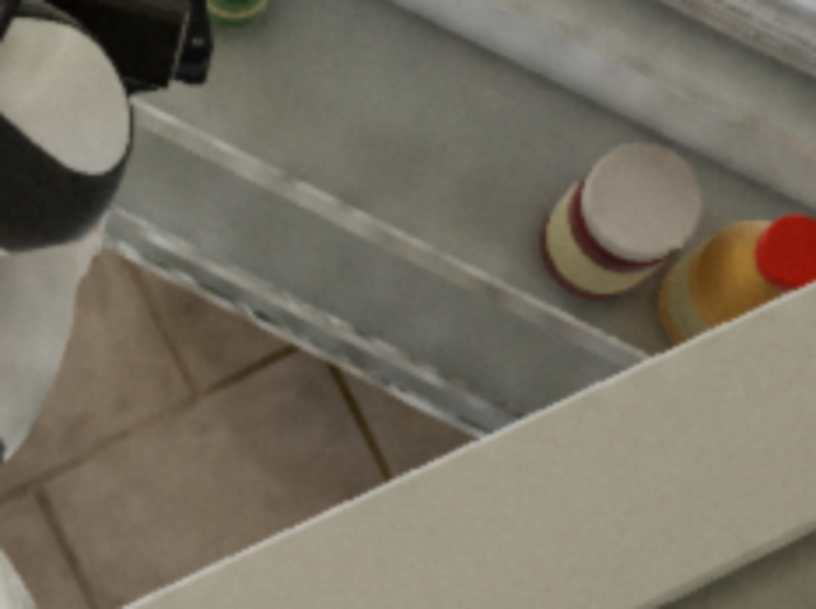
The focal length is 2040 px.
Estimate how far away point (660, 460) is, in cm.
45.6
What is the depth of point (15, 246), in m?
0.794
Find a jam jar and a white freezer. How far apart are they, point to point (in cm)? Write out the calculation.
Jam jar: at (642, 190), depth ~ 111.3 cm
White freezer: at (625, 554), depth ~ 45.1 cm
Difference in the image plane ~ 16.0 cm
Depth difference = 111.3 - 45.1 = 66.2 cm
Straight-line distance = sqrt(difference in the image plane**2 + depth difference**2) = sqrt(16.0**2 + 66.2**2) = 68.1 cm
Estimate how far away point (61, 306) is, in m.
0.883
